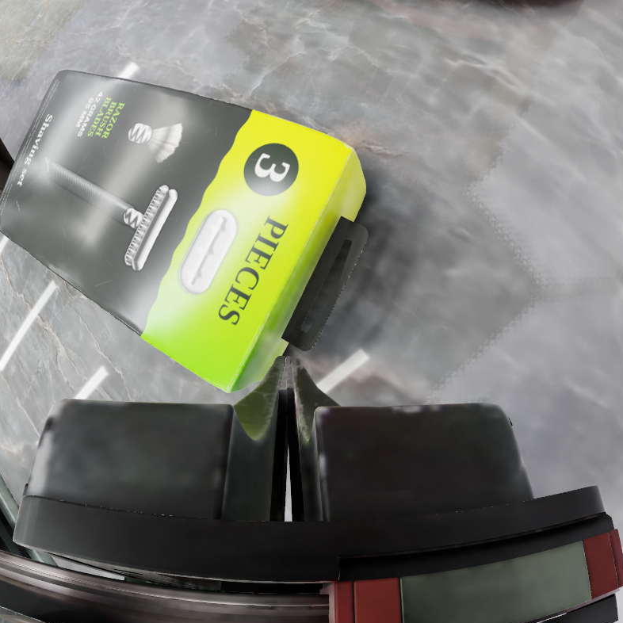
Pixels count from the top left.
Prompt: Would you say point (334, 35) or the black shaving razor box located at (217, 268) is farther from the camera?
Response: Point (334, 35).

Prompt: Say the depth of point (109, 93).
Response: Approximately 5.9 in.

Prompt: I want to know how far the black shaving razor box located at (217, 268) is from point (433, 173).
Response: Approximately 4.2 in.

